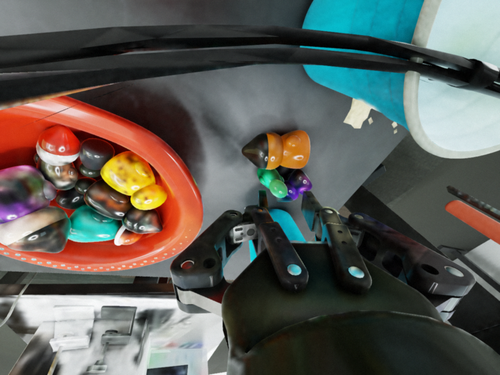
* **estimated depth of the small green toy seen at column 269, row 178 (cm):** 17.8
* **TCP correction for the small green toy seen at column 269, row 178 (cm; use signs: + is right and up):** -1.4, 1.7
* **fingertip centering move for the spot at column 160, row 135 (cm; count right and up as positive):** -11.4, 6.1
* **TCP advance needed to reach the spot at column 160, row 135 (cm):** 0.6
